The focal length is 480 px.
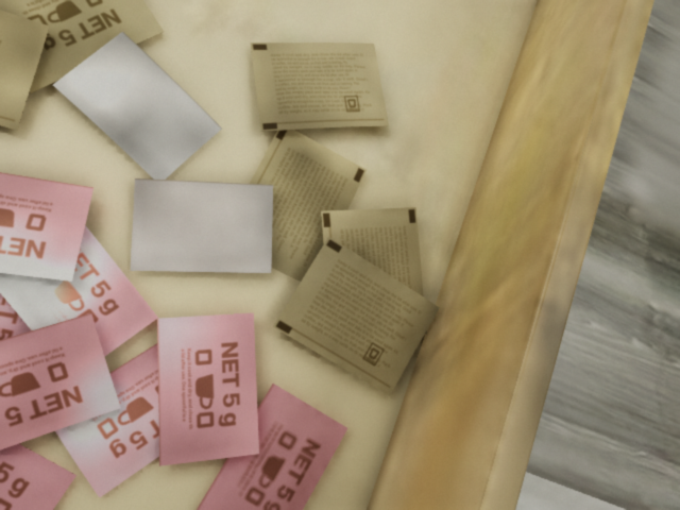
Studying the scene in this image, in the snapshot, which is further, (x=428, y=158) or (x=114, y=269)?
(x=428, y=158)

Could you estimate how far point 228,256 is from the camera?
0.679 ft

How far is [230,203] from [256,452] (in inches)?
4.13

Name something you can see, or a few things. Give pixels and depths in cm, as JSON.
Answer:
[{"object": "pink packet", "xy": [104, 456], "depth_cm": 18.9}, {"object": "beige packet", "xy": [392, 322], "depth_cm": 21.9}, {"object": "white packet", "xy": [226, 221], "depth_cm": 20.8}]

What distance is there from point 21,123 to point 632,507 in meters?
1.296

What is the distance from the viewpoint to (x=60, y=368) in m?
0.184

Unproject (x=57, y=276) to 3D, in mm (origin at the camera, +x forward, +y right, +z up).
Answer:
(186, -109, -8)

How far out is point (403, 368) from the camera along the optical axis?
0.221 meters

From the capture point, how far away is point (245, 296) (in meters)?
0.212

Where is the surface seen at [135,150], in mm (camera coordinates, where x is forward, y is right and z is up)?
(207, -88, 45)

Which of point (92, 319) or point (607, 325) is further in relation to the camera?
point (607, 325)

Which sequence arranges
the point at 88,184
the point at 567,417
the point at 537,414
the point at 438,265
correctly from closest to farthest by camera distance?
the point at 537,414 < the point at 88,184 < the point at 438,265 < the point at 567,417

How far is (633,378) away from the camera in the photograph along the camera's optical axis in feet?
3.592

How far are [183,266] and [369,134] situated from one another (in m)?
0.108

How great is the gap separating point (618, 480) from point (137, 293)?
1196 mm

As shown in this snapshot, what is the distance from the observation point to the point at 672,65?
1.246 metres

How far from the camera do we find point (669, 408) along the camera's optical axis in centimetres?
110.7

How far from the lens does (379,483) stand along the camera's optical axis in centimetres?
21.0
